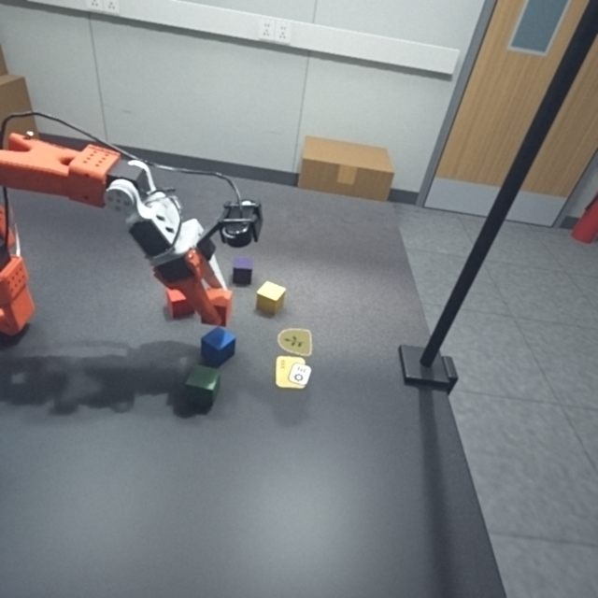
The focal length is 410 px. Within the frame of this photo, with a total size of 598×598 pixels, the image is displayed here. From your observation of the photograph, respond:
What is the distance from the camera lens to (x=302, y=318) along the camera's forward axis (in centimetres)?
58.1

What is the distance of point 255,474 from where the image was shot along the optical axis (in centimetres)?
39.4

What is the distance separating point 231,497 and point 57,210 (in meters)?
0.591

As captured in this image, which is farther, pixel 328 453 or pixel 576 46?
pixel 328 453

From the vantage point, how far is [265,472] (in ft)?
1.301

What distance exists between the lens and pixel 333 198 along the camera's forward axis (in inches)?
35.84

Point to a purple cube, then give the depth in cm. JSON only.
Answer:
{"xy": [246, 266], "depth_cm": 60.8}

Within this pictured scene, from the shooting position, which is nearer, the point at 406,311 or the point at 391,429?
the point at 391,429

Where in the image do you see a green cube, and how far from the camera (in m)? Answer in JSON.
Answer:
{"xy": [198, 381], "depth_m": 0.432}

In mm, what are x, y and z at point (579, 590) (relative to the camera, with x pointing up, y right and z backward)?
(-736, 710, -1043)

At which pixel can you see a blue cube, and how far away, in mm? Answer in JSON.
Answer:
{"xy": [218, 338], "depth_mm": 485}

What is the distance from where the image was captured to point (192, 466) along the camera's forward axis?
0.391 meters

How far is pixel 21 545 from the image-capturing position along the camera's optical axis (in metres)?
0.322

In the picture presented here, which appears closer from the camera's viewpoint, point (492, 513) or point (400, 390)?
point (400, 390)

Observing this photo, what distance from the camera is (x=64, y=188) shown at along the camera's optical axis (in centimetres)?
35.6

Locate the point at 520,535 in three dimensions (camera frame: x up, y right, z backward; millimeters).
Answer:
(-649, 608, -1130)

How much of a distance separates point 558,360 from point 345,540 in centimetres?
173.1

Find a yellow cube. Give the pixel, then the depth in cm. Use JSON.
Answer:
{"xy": [267, 299], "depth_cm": 56.3}

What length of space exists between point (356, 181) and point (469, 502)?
2032mm

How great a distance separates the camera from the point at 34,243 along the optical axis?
2.060ft

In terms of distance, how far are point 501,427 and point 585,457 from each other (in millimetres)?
273
